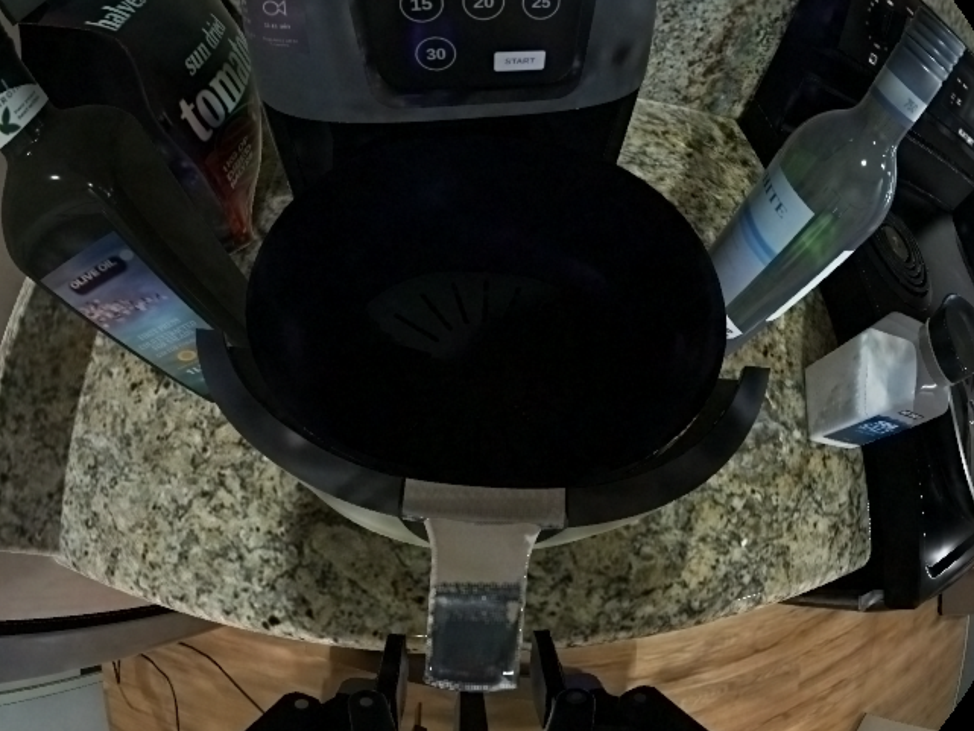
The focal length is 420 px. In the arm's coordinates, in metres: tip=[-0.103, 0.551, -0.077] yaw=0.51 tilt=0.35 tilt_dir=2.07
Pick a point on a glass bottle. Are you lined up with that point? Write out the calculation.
Glass bottle: pixel (793, 254)
Going straight down, the gripper lands at: (468, 636)
Offset right in the picture ≈ 0.191 m
Offset up in the picture ≈ 0.177 m
Picture right, in the arm's axes = (cos(yaw), sin(yaw)) = (cos(0.51), sin(0.51)) = (0.873, 0.488)
Picture up, in the arm's axes = (-sin(yaw), cos(yaw)) = (-0.488, 0.873)
Move = offset right · picture right + offset up · picture up = 0.191 · (0.873, 0.488) + 0.177 · (-0.488, 0.873) = (0.080, 0.248) m
Target = tip + move = (-0.103, 0.551) + (0.080, 0.248) = (-0.023, 0.799) m
Distance to move = √(0.080² + 0.248²) = 0.261 m
Lined up (within 0.02 m)? 0.261 ≥ 0.02, so no
